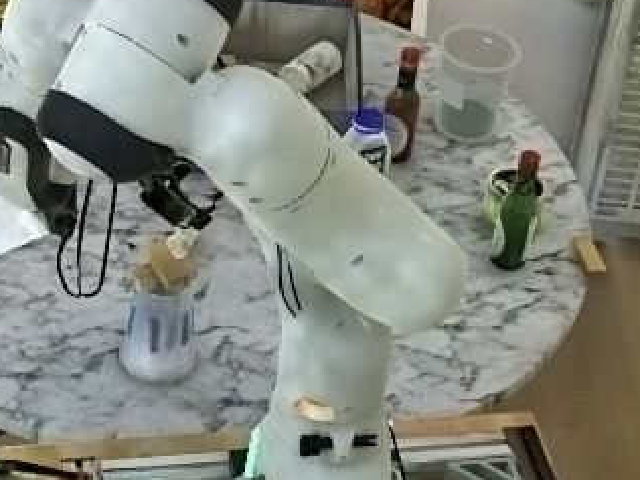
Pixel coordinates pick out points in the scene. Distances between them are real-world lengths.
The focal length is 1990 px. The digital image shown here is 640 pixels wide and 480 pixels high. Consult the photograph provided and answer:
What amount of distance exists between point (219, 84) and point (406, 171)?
1.12 meters

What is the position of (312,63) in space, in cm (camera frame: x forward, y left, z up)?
(286.5, 1.0, 25.4)

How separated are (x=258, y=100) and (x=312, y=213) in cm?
14.1

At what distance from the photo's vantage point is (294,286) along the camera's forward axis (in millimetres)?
1935

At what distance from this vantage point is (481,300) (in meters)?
2.57

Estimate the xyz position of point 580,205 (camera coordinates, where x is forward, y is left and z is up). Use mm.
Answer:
(2753, -362, 48)

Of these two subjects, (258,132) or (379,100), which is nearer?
(258,132)

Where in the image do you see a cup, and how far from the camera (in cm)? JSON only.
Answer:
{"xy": [167, 357], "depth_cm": 236.3}

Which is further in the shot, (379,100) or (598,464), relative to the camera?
(598,464)

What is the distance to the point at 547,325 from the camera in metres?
2.54

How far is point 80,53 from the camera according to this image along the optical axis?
5.434 ft

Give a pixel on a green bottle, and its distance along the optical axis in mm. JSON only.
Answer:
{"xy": [503, 256], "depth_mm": 2603}

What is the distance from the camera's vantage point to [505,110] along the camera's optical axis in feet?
9.58

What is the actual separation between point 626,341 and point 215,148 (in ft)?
7.09

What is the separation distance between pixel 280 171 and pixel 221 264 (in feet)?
2.91

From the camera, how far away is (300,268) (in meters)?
1.91

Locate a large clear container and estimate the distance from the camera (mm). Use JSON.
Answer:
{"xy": [485, 84], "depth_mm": 2766}

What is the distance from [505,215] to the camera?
2569mm

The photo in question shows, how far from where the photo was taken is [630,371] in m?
3.64
